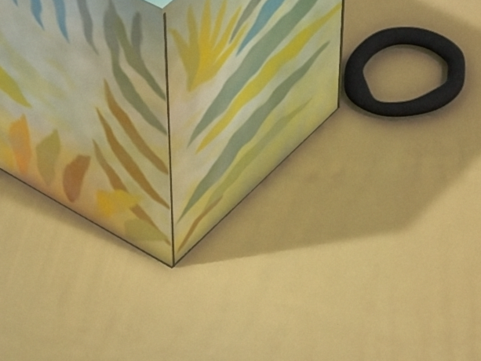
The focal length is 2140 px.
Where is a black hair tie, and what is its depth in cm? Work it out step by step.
Position in the image: (388, 38)
Opposite edges: (343, 72), (465, 72)
Size in pixels = 465 - 343 = 122 px
Actual size ≈ 5.0 cm
Distance = focal length × actual size / size in pixels = 2140 × 5.0 / 122 = 87.7 cm
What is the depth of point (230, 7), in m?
0.765
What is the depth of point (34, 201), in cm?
83.6
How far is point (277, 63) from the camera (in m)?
0.814
